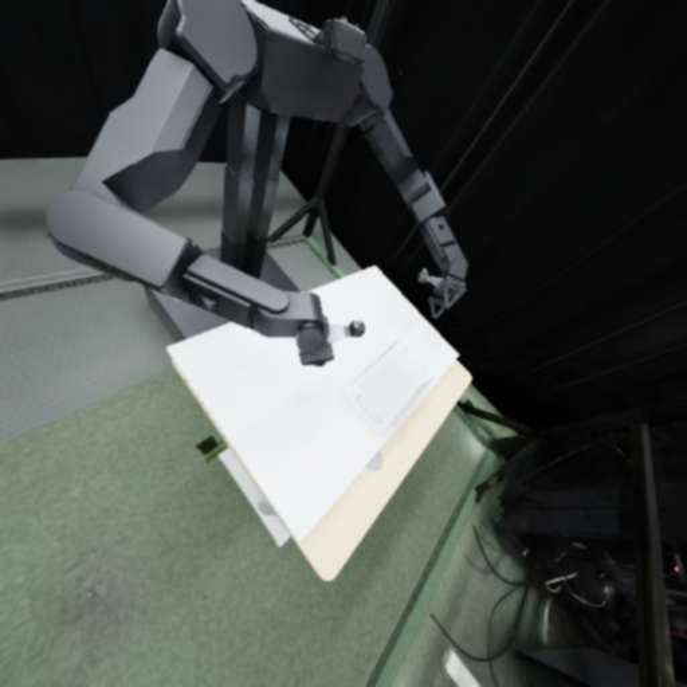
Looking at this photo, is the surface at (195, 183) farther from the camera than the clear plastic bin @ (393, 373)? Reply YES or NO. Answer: YES
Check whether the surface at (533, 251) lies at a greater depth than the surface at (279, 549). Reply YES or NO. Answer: YES
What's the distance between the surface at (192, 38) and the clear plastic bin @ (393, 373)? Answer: 0.788 meters
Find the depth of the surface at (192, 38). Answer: 0.372 meters
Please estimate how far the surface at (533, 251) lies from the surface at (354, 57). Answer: 1.371 meters
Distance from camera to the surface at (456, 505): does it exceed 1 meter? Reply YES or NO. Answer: YES
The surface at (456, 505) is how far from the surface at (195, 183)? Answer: 2.677 meters
